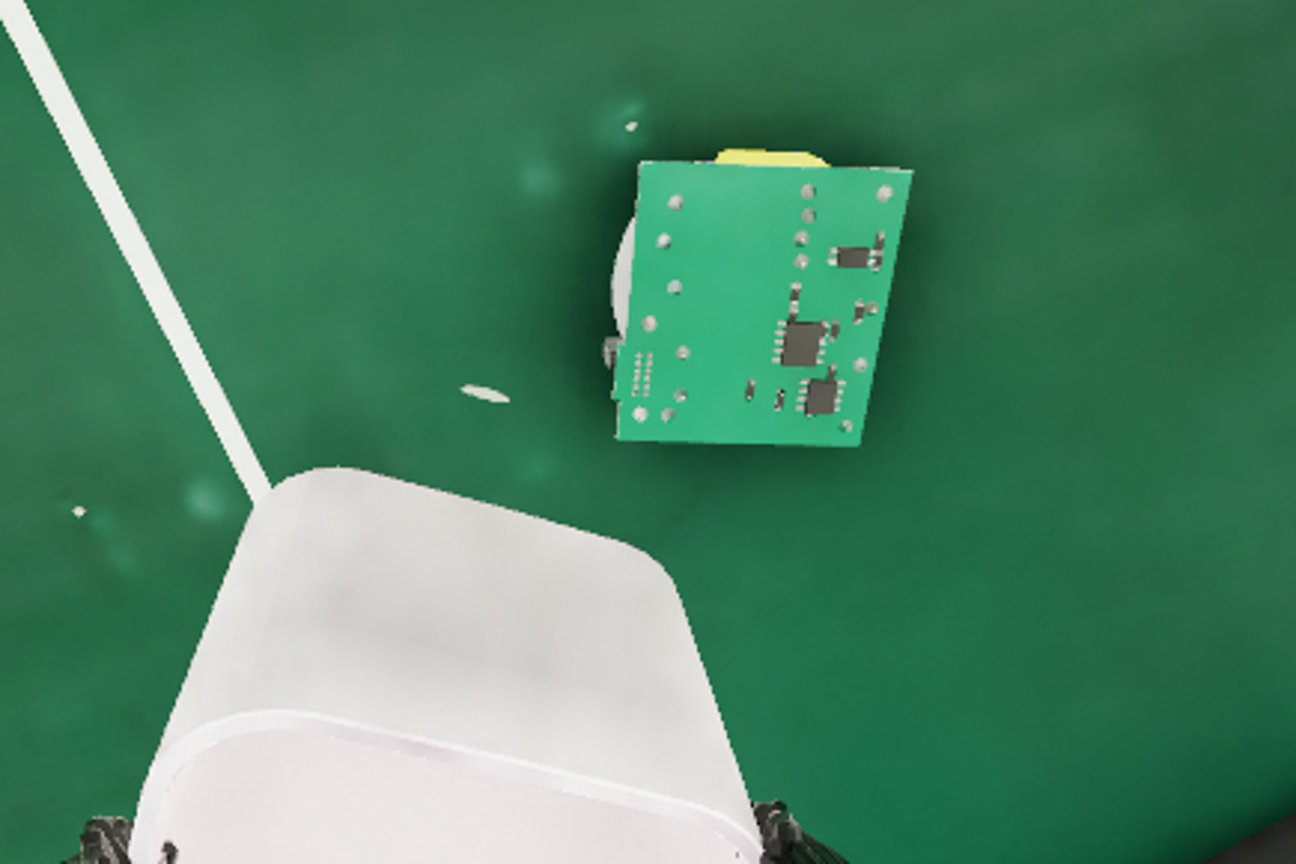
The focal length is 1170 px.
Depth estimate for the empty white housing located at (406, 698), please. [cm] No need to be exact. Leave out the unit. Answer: 8
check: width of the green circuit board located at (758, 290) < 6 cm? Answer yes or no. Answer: yes
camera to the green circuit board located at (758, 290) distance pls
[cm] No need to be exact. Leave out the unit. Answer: 16
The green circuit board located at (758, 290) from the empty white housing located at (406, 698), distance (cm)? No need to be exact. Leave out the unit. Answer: 10
